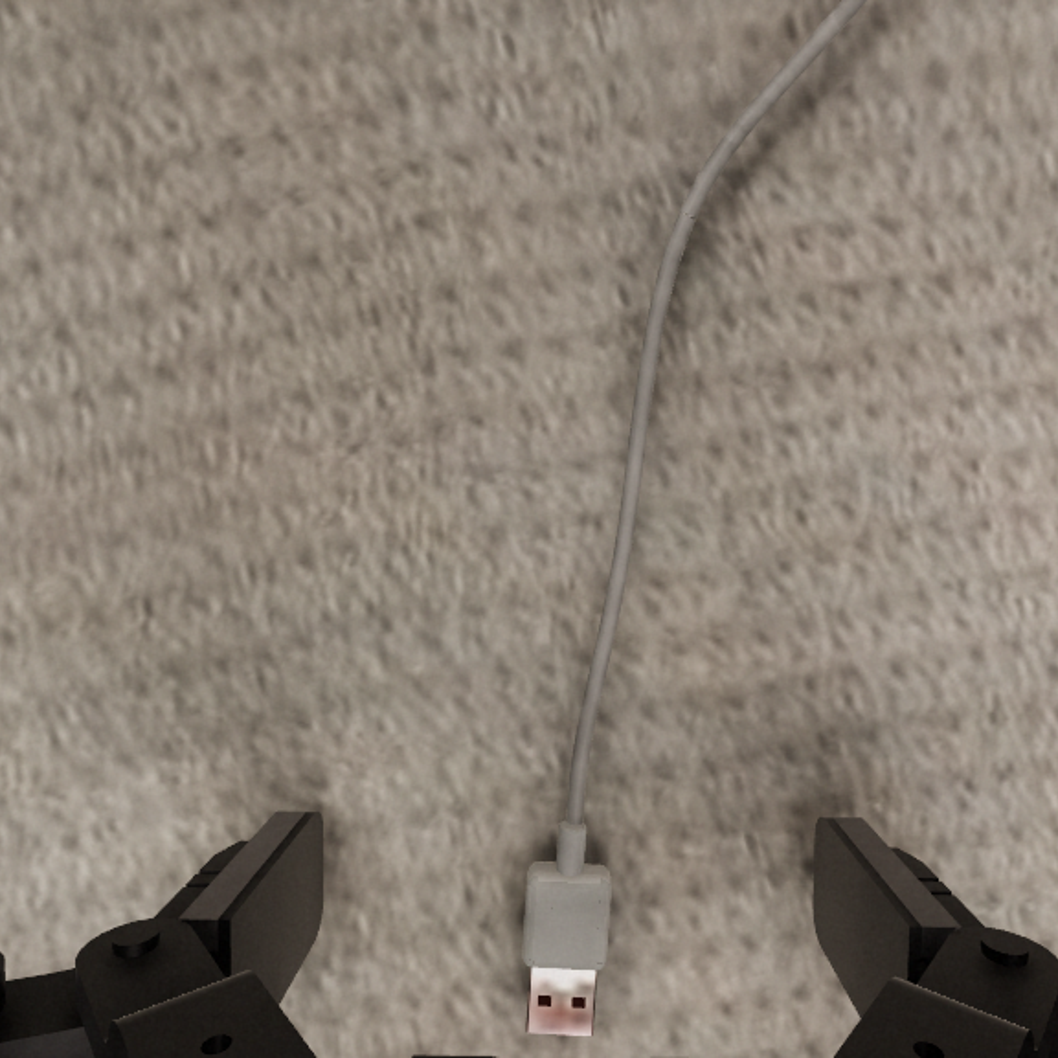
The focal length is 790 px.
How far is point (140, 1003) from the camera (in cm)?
8.1
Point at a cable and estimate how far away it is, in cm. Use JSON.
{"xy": [660, 303], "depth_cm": 13.3}
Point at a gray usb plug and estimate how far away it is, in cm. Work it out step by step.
Position in the image: (575, 950)
Opposite edges: (559, 1033), (572, 824)
Size in the image = sqrt((572 - 559)^2 + (1033 - 824)^2) = 209 px
True size ≈ 3.8 cm
Distance = focal length * true size / size in the image = 790 * 3.8 / 209 = 14.4 cm
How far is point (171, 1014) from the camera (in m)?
0.072
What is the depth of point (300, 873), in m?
0.124
